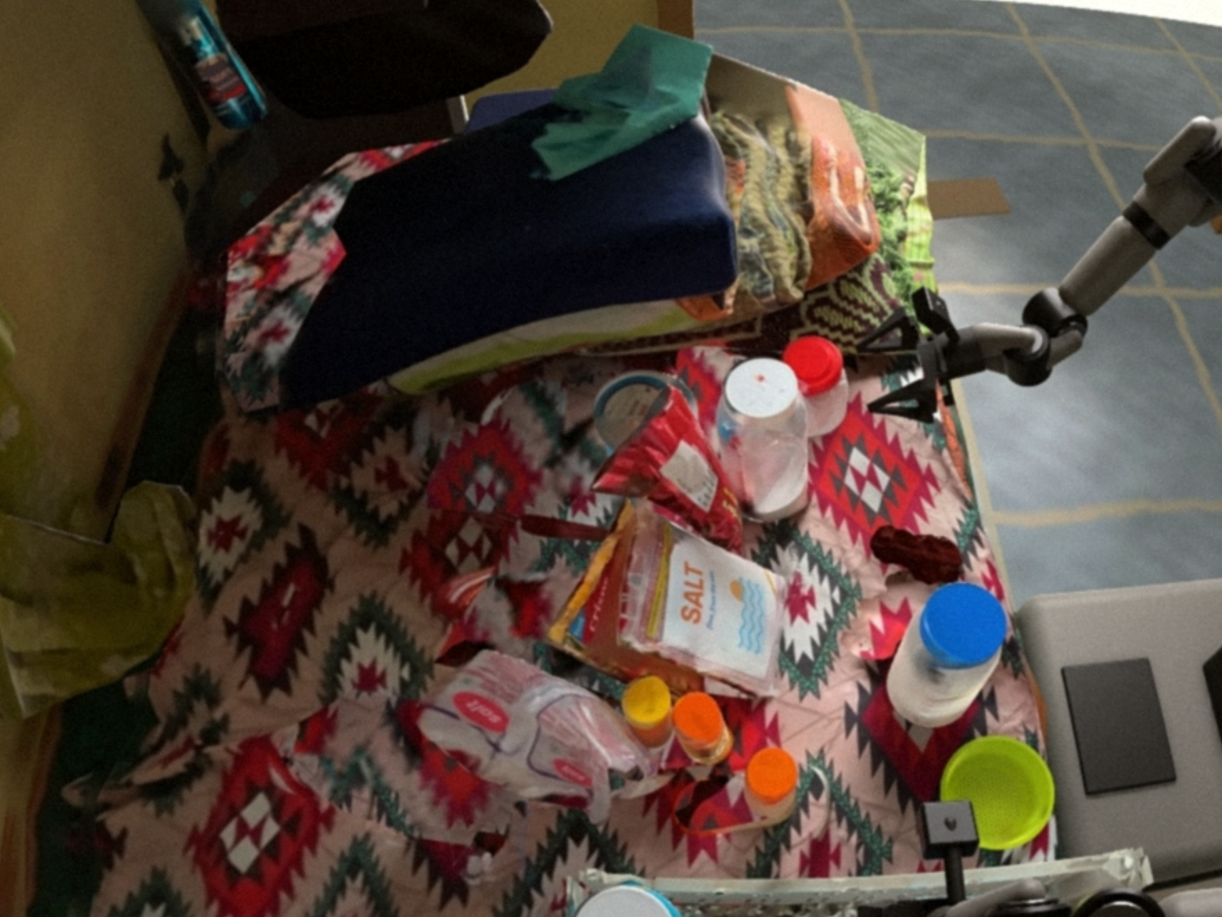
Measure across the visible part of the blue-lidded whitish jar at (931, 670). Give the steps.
Physical size ≈ 8.8 cm
Edges: (897, 652), (976, 695)
Size in pixels = sqrt((976 - 897)^2 + (695 - 652)^2) = 90 px
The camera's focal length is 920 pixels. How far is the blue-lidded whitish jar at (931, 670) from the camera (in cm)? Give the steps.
Depth = focal length * physical size / size in pixels = 920 * 8.8 / 90 = 90.0 cm
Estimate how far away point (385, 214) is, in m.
1.115
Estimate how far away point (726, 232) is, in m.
0.973
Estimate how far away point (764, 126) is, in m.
1.199
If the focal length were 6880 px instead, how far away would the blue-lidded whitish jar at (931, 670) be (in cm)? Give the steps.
Depth = focal length * physical size / size in pixels = 6880 * 8.8 / 90 = 672.7 cm
